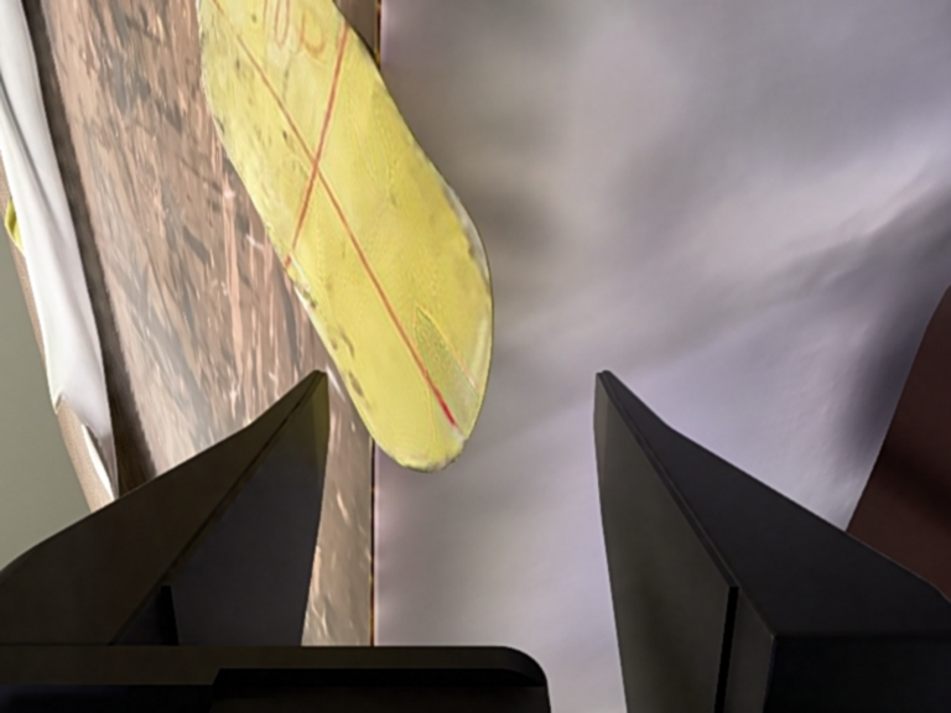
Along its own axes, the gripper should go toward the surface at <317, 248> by 1.6 inches left and 0.7 inches up.
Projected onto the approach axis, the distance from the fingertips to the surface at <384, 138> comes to 1.3 inches.
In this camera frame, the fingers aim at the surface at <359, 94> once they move up.
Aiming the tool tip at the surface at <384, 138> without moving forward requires 0.7 inches left and 1.9 inches up.
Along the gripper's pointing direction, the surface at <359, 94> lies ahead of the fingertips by 1.6 inches.
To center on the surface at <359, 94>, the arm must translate left.
